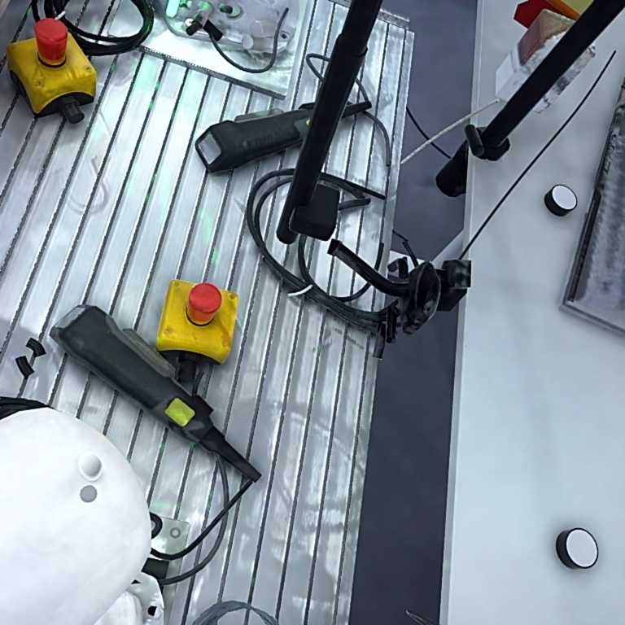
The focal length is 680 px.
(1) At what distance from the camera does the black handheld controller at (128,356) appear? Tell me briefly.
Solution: Maybe 69.3 cm.
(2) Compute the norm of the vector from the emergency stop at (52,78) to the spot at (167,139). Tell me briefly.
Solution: Somewhere around 14.8 cm.
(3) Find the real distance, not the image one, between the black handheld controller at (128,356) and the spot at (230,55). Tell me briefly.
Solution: Just about 46.8 cm.
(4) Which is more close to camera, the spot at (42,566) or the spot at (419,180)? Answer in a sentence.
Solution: The spot at (42,566) is closest.
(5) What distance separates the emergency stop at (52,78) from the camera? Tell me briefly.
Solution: 77.9 cm, roughly.
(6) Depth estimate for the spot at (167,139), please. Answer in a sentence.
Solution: It's about 85.9 cm away.
